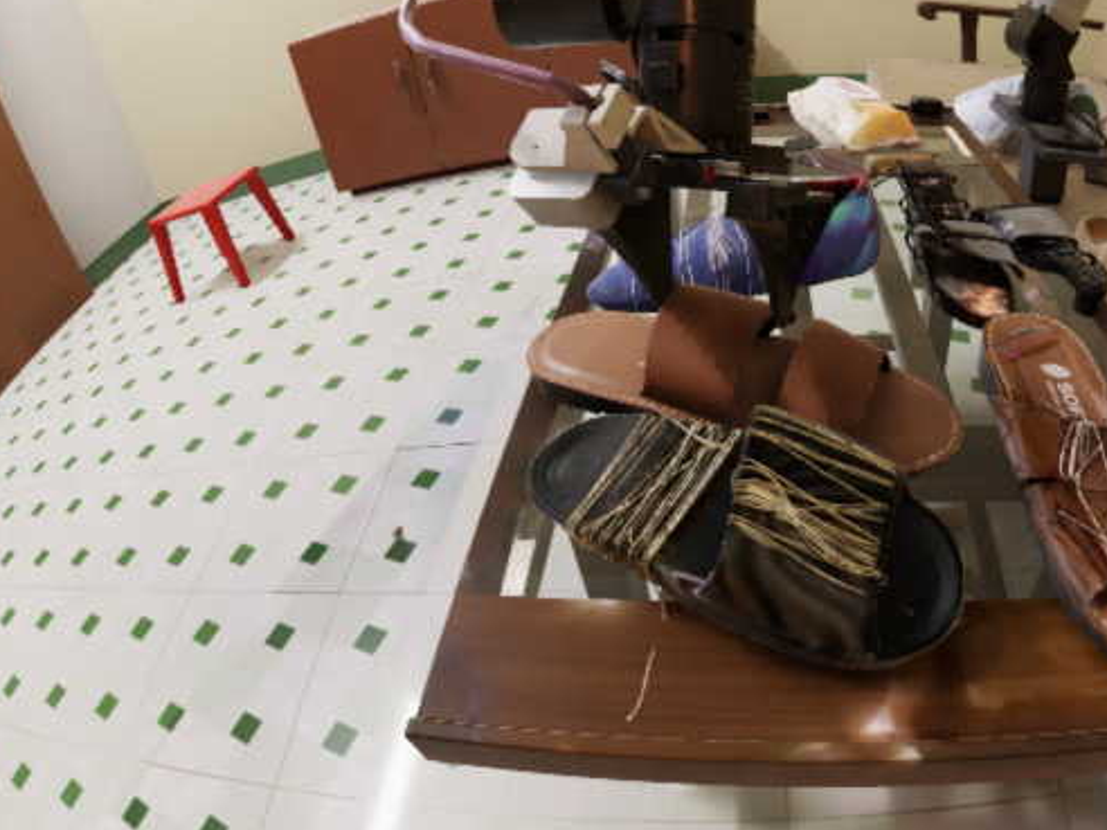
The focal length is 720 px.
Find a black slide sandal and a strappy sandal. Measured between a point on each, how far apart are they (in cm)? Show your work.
Black slide sandal: at (779, 572), depth ≈ 27.7 cm
Strappy sandal: at (1036, 253), depth ≈ 49.6 cm
Offset in the image plane ≈ 36.2 cm
Depth offset = 49.6 − 27.7 = 21.9 cm
Total distance = √(offset in the image plane² + depth offset²) = √(36.2² + 21.9²) = 42.3 cm
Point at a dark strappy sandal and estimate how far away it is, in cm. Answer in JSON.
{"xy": [979, 275], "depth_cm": 48.4}
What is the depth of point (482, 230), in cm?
175.1
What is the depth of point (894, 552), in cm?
31.0
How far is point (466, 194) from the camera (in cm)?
197.6
